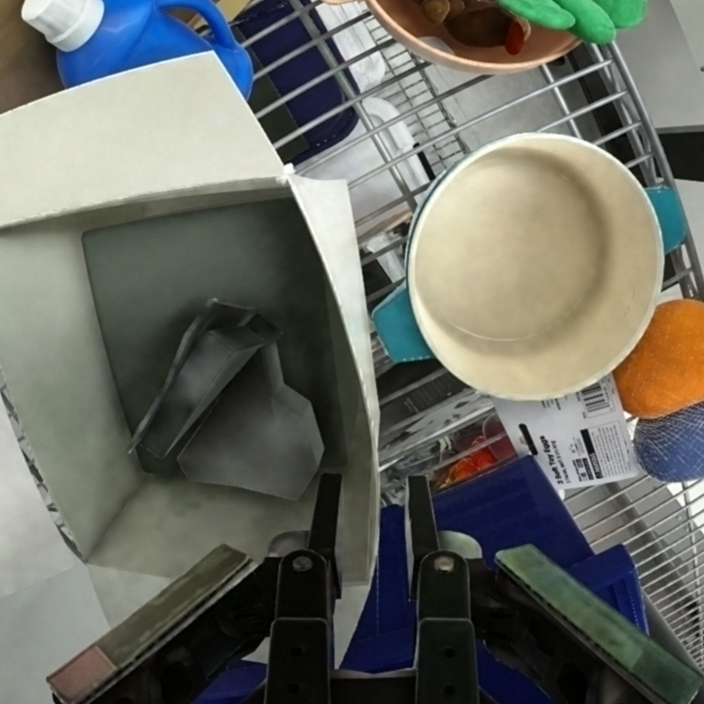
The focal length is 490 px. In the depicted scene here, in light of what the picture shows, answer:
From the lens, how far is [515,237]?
0.252 m

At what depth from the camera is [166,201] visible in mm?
253

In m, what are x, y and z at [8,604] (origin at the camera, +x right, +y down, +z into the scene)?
(-0.673, 0.495, 0.703)

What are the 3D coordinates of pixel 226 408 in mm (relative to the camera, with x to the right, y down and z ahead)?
(-49, 22, 187)

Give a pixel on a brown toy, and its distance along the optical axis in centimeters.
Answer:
(461, 9), 17.3 centimeters

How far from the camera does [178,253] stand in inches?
7.53

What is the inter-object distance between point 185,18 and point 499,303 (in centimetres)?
23.8

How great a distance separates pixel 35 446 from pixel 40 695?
91.4cm

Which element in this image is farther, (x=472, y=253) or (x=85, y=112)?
(x=472, y=253)

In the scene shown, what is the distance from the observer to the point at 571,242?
0.824ft

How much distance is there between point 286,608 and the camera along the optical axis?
0.100 meters

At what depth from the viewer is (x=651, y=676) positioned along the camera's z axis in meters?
0.069

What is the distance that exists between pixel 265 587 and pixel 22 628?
0.983 meters

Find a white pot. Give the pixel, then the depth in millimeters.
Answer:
(494, 274), 260 millimeters

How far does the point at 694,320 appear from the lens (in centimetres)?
22.0

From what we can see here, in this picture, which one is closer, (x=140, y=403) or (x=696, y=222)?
(x=140, y=403)

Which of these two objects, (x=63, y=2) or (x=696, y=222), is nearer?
(x=63, y=2)

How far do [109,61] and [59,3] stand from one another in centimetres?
3.2

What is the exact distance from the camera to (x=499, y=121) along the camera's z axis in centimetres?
87.9
